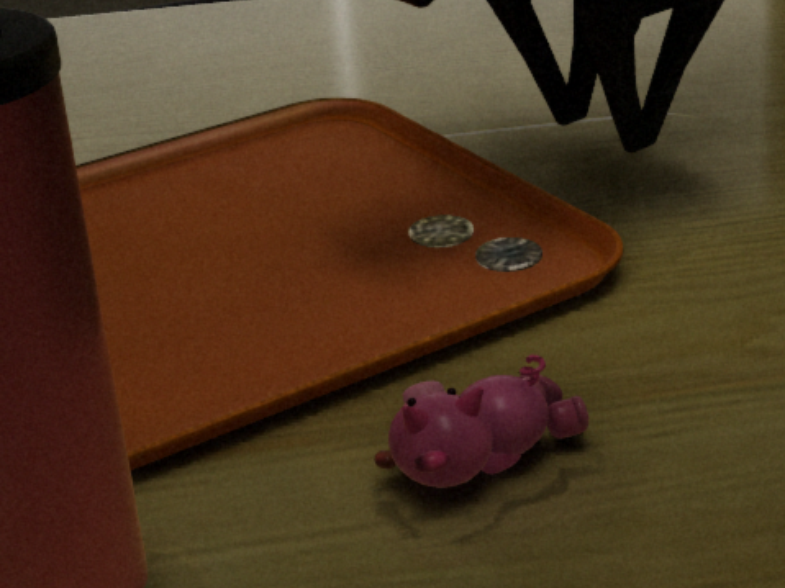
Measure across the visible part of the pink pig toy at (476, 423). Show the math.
Physical size ≈ 2.7 cm
Opposite edges: (466, 388), (492, 473)
Size in pixels = √((492 - 466)² + (473 - 388)²) = 89 px
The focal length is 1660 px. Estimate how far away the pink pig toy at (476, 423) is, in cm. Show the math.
Depth = focal length · physical size / size in pixels = 1660 · 2.7 / 89 = 50.4 cm
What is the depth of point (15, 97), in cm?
37.7
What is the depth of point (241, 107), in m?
0.778
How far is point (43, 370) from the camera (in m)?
0.407
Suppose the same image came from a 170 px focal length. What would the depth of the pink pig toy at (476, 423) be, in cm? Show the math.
Depth = focal length · physical size / size in pixels = 170 · 2.7 / 89 = 5.2 cm
